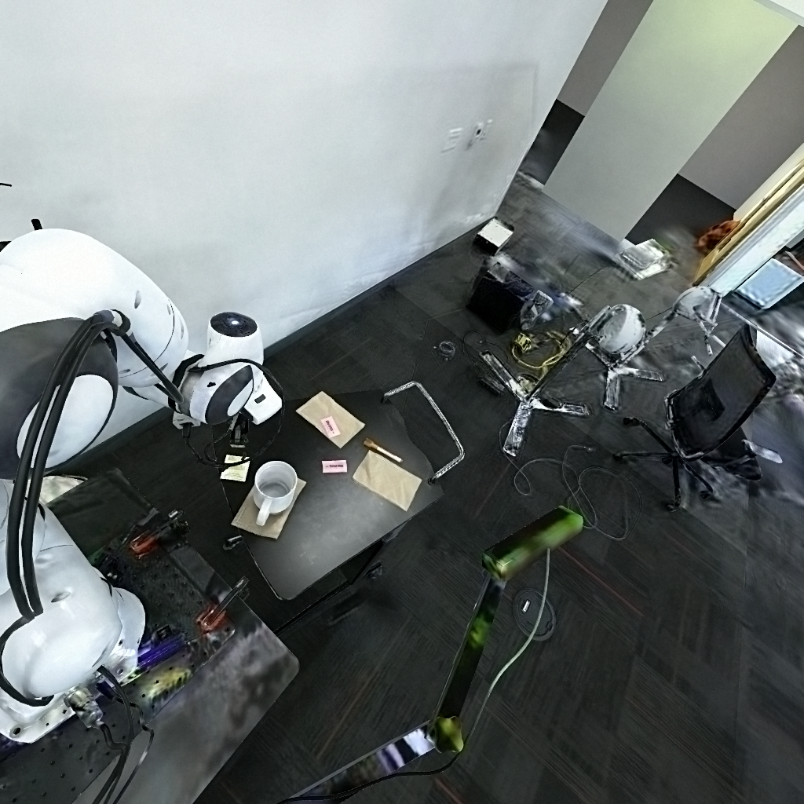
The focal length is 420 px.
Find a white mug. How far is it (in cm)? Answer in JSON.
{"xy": [276, 491], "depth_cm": 98.4}
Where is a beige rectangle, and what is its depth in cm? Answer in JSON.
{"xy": [378, 476], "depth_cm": 111.4}
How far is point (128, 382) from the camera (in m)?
0.423
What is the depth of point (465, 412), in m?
2.713
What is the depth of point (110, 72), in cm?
98.6
